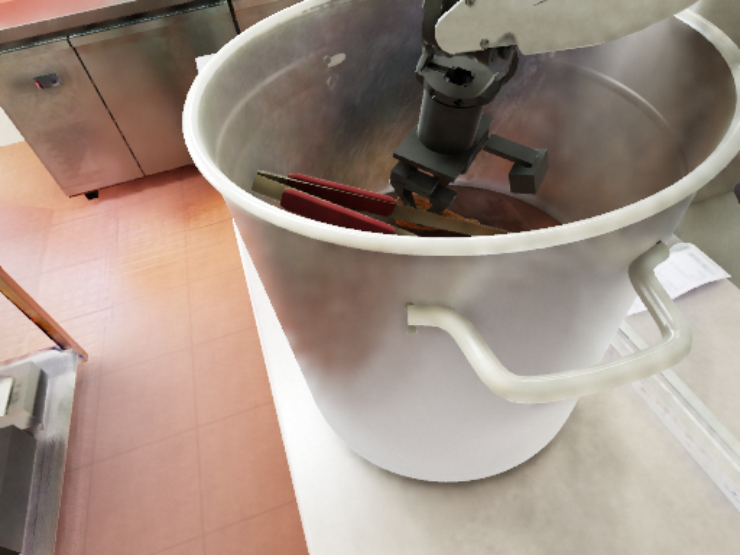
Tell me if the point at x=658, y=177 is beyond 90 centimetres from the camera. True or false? false
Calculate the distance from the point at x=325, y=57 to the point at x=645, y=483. 53.0 centimetres
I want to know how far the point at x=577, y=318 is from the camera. 29.0 centimetres
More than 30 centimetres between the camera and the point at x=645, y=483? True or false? true
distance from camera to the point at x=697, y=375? 54.5 centimetres
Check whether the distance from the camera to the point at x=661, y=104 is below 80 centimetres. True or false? true
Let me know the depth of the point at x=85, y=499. 128.2 centimetres
